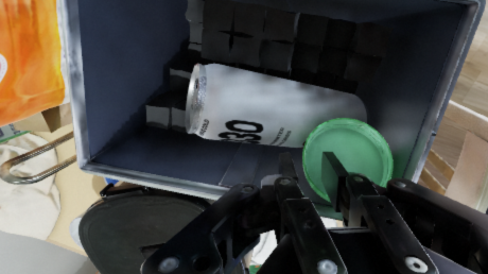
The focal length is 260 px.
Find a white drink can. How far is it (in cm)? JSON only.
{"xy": [254, 110], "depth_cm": 17.7}
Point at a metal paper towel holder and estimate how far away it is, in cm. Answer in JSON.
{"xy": [38, 177], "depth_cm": 26.7}
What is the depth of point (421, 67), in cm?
16.4
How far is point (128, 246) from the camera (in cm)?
25.4
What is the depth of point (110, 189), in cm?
23.9
